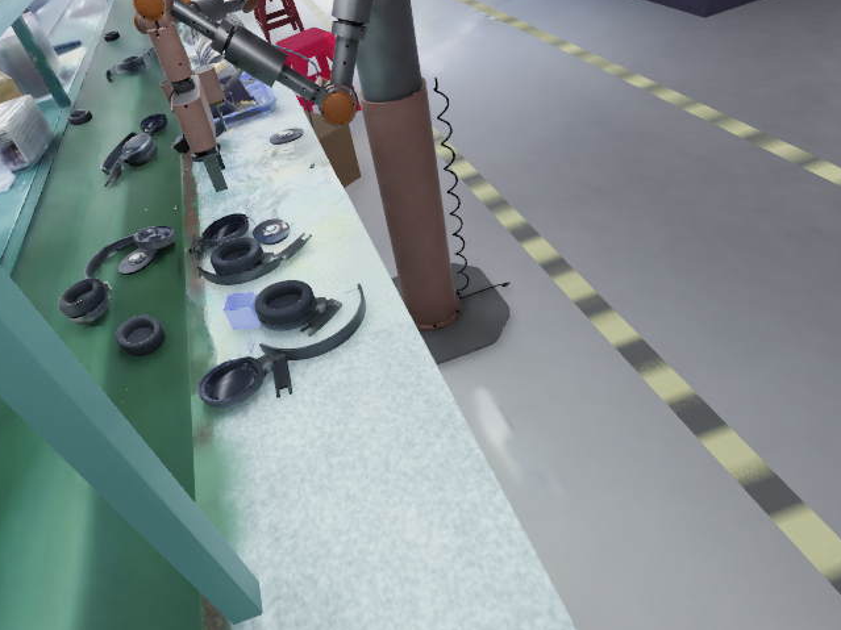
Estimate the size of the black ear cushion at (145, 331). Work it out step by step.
Physical size: about 8.1 cm
Edges: (121, 348), (160, 322)
Size in pixels = sqrt((160 - 121)^2 + (348 - 322)^2) = 47 px
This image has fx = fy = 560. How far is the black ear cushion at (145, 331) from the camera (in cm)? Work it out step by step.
Distance = focal length * physical size / size in pixels = 560 * 8.1 / 47 = 96.5 cm
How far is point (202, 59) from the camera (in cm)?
214.4
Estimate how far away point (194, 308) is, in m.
1.069
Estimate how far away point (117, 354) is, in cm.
101.9
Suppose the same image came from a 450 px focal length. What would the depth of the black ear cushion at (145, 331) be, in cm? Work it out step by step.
Distance = focal length * physical size / size in pixels = 450 * 8.1 / 47 = 77.6 cm
